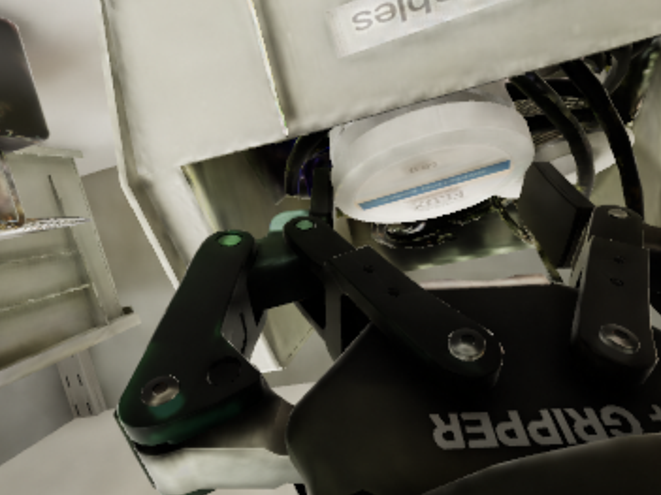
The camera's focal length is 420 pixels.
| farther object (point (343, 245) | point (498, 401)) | point (343, 245) |
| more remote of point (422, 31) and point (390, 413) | point (422, 31) |
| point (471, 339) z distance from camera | 6.9 centimeters |
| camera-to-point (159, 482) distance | 7.3 centimeters |
